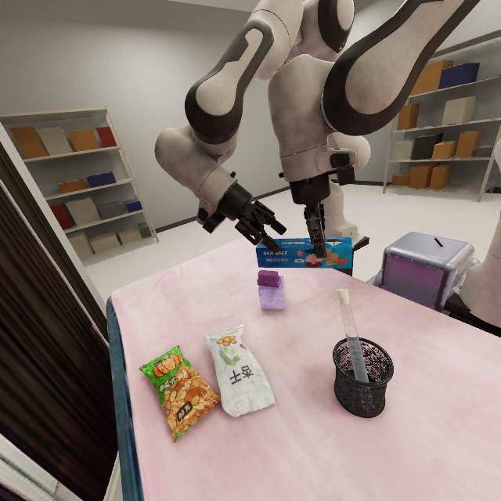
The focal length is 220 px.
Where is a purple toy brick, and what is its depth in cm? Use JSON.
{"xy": [272, 276], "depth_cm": 60.4}
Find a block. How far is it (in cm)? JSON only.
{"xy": [278, 298], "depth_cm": 62.1}
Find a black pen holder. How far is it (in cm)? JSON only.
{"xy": [342, 391], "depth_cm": 38.1}
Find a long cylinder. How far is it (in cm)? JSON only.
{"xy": [357, 368], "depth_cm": 37.9}
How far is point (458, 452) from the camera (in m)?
0.319
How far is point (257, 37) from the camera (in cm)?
40.6
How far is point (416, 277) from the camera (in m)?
0.734
